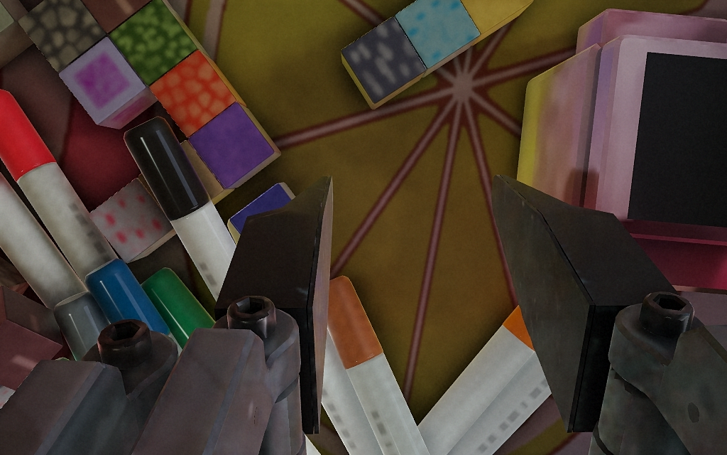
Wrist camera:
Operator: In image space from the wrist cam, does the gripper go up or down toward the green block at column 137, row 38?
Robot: up
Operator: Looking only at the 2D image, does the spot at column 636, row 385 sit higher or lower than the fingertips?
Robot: lower
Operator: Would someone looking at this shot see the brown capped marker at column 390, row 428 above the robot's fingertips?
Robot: nope
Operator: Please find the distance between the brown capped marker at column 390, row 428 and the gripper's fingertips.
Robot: 102 mm
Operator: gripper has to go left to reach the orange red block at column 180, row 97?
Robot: yep
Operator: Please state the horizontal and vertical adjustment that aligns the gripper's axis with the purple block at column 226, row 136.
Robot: left by 53 mm and down by 12 mm
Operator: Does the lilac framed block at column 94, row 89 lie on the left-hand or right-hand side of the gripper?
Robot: left
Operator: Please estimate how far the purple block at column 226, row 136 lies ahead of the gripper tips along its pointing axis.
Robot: 70 mm
